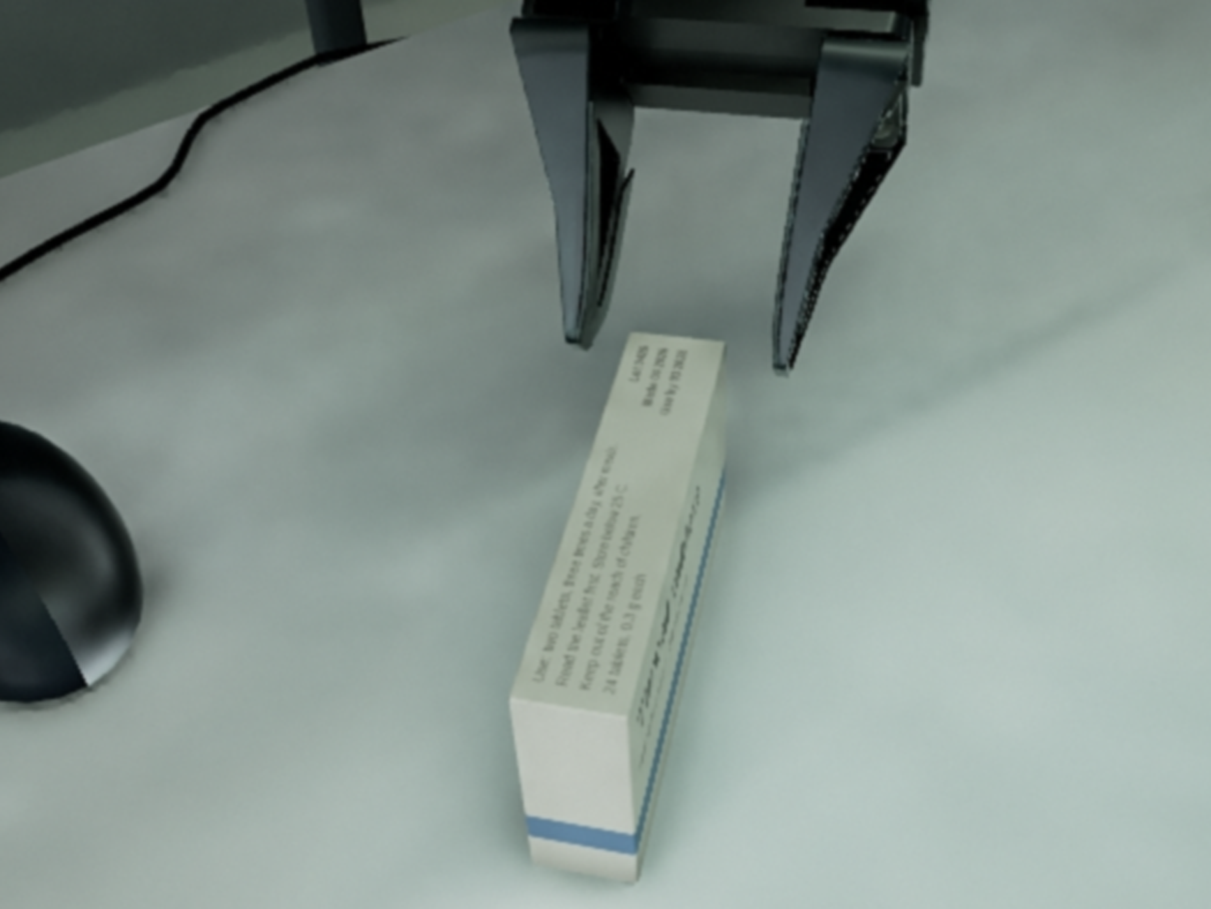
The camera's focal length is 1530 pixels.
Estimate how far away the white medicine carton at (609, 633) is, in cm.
37.1
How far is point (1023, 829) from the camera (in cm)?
34.9
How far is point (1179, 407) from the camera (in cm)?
44.9
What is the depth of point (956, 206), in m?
0.53
